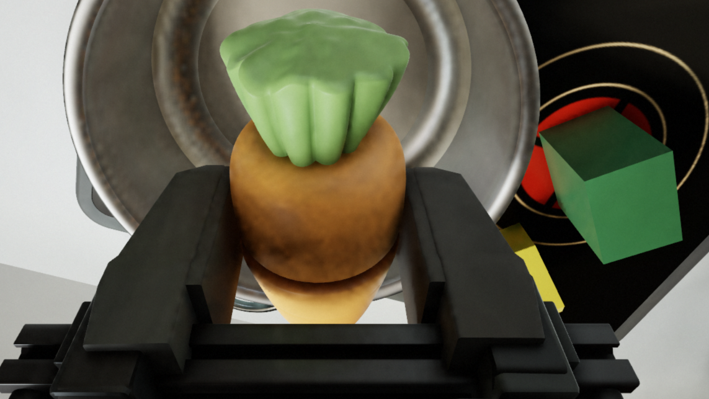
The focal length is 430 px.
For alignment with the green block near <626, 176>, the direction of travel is right.
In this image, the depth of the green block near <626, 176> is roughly 136 mm.
